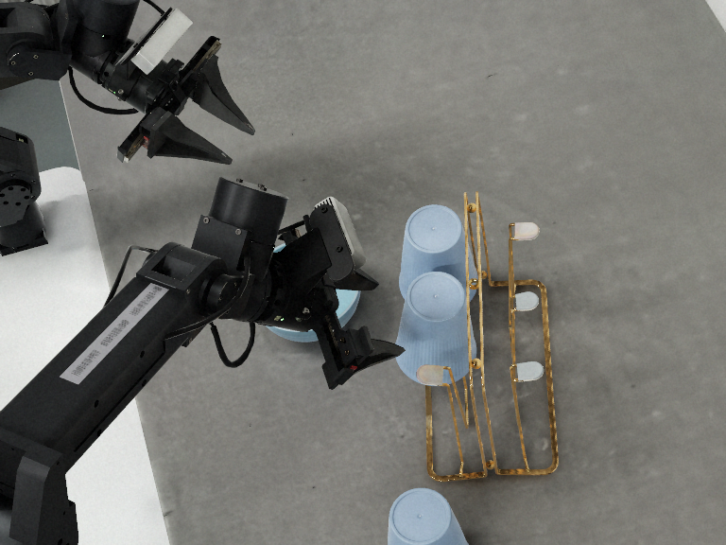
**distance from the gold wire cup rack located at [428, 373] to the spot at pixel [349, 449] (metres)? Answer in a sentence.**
A string stretched from the gold wire cup rack located at [428, 373] to the spot at pixel [349, 449] would measure 0.17 m.

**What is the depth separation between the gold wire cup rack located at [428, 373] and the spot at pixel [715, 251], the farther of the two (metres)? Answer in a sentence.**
Subtracting the depth of the gold wire cup rack located at [428, 373] from that of the spot at pixel [715, 251] gives 0.21 m.

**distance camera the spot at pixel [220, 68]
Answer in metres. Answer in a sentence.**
The depth at the spot at pixel [220, 68] is 1.79 m.

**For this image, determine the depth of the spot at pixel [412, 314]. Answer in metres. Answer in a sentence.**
The estimated depth of the spot at pixel [412, 314] from the camera is 1.37 m.

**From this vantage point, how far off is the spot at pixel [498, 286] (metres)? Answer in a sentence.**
The depth at the spot at pixel [498, 286] is 1.54 m.

